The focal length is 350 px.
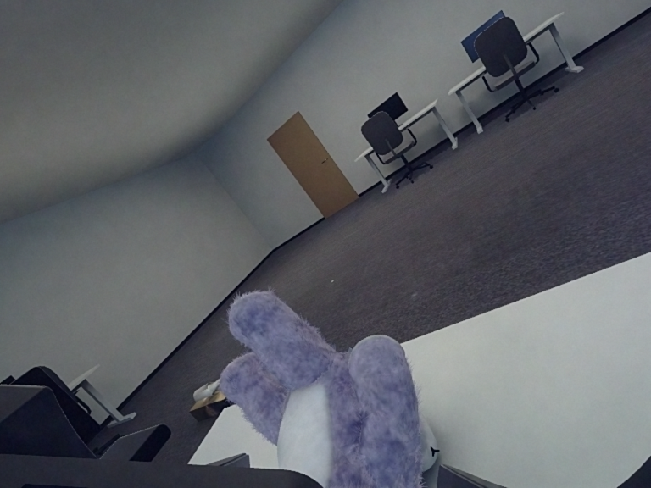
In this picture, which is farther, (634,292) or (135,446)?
(135,446)

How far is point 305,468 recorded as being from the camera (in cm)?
22.3

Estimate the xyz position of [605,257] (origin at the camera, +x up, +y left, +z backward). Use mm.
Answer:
(-59, -1176, -1462)

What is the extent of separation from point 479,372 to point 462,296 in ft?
5.473

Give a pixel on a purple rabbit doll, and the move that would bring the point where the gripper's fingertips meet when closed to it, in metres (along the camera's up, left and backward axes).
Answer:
[375, 393], offset (-0.004, -0.024, -0.080)

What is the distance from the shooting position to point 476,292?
1833mm

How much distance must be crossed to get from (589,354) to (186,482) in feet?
1.107

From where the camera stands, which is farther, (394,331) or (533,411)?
(394,331)

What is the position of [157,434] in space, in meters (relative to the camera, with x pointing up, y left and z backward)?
(-0.848, 0.750, -1.552)

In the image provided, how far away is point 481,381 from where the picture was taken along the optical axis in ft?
1.058

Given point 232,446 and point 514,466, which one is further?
point 232,446

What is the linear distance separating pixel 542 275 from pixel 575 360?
61.48 inches

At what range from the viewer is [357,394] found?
0.741 ft

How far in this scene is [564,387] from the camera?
26.8 centimetres

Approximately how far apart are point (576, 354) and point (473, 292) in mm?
1680

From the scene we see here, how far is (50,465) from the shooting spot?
0.035m

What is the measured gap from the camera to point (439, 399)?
0.336 meters

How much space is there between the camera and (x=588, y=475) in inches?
8.36
